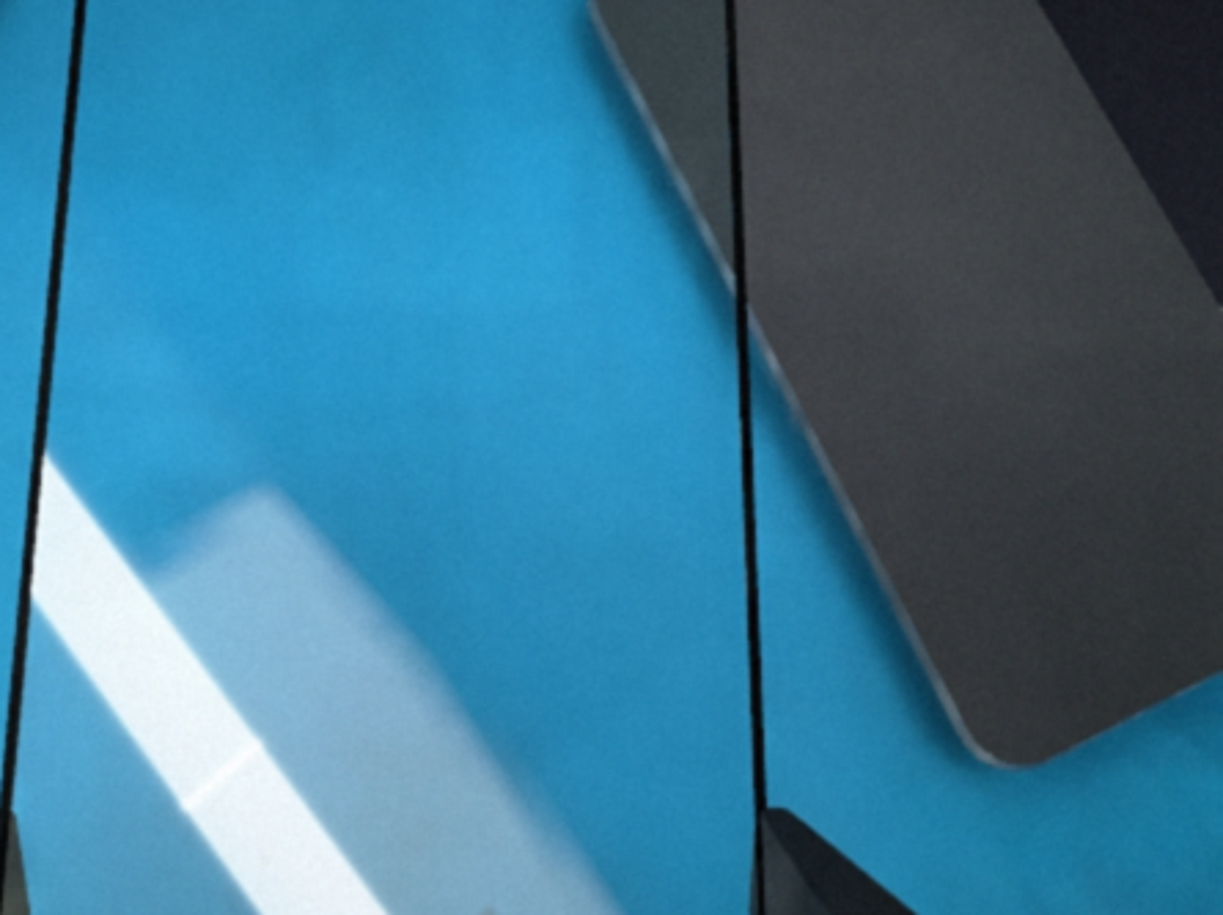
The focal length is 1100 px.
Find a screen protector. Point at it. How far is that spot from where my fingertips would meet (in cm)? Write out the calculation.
Where the fingertips would meet: pixel (388, 862), depth ~ 10.7 cm
Screen protector: pixel (526, 605), depth ~ 10.6 cm
Ahead = object depth - fingertip depth = 10.6 - 10.7 = -0.1 cm
Right of the fingertips ~ 1.3 cm
Down from the fingertips ~ -2.5 cm
Straight-line distance = sqrt(ahead**2 + right**2 + down**2) = sqrt((-0.1)**2 + 1.3**2 + (-2.5)**2) = 2.8 cm
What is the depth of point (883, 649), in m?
0.18
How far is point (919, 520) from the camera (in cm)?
17.6
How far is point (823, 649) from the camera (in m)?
0.18
